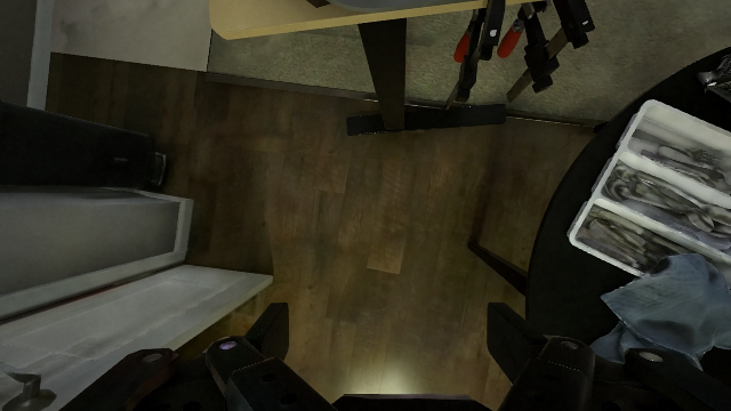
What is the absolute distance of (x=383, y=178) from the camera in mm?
1388

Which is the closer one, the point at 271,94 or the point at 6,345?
the point at 6,345

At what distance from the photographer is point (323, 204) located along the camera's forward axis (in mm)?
1424

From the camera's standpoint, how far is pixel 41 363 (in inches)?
26.40

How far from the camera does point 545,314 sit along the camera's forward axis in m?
0.630

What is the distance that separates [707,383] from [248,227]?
5.033 ft

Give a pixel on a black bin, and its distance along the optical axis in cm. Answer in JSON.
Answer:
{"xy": [89, 163], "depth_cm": 123.2}

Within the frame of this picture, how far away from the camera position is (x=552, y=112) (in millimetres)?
1289

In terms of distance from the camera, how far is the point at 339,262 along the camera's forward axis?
1.425 m

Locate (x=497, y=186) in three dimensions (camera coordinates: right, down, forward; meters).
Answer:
(0.561, -0.080, 1.332)

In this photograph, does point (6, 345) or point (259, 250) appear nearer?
point (6, 345)

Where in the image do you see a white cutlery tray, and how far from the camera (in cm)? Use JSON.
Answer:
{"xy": [657, 119], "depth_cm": 58.1}

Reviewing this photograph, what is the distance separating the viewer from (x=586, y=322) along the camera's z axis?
2.040 feet

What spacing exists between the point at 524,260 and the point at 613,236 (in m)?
0.783

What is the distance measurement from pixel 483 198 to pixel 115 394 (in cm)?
139.2

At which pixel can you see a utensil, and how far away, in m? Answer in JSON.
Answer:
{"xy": [591, 225], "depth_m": 0.604}

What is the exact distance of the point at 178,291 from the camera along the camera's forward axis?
1.154 m

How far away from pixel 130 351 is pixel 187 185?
91.8cm

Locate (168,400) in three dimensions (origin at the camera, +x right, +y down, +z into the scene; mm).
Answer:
(-51, 50, 81)

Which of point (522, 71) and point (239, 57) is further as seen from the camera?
point (239, 57)

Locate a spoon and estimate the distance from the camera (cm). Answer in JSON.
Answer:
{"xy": [722, 214], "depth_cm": 57.8}
